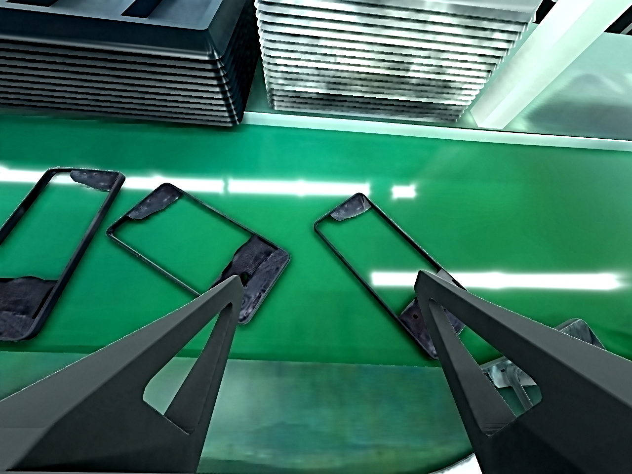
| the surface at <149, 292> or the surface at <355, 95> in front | The surface at <149, 292>. |
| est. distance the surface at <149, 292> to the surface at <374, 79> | 34.6 centimeters. |
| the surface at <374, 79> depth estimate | 24.5 centimeters. |
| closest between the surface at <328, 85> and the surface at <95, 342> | The surface at <95, 342>. |
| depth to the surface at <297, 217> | 22.1 centimeters. |
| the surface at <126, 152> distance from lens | 23.8 centimeters. |
